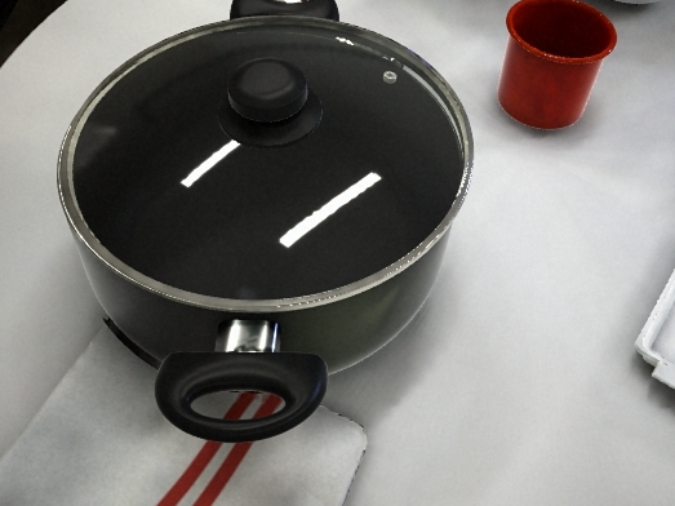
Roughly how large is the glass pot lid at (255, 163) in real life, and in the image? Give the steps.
True span ≈ 24.2 cm
Opposite edges: (61, 163), (473, 163)
Span in pixels = 473 − 61 = 412 px
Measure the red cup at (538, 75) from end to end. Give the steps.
True span ≈ 11.5 cm
Opposite edges: (517, 121), (575, 0)
Span in pixels = √((575 − 517)² + (121 − 0)²) = 134 px
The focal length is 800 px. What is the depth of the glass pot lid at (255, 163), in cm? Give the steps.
Depth = focal length × true span ÷ span in pixels = 800 × 24.2 ÷ 412 = 47.0 cm
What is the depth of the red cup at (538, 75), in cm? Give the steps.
Depth = focal length × true span ÷ span in pixels = 800 × 11.5 ÷ 134 = 68.7 cm
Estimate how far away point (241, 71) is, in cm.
45.5
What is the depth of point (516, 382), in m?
0.519
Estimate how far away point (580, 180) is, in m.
0.653
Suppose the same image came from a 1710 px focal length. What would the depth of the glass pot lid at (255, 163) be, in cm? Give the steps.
Depth = focal length × true span ÷ span in pixels = 1710 × 24.2 ÷ 412 = 100.4 cm
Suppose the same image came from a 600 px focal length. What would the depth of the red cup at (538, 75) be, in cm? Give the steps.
Depth = focal length × true span ÷ span in pixels = 600 × 11.5 ÷ 134 = 51.5 cm
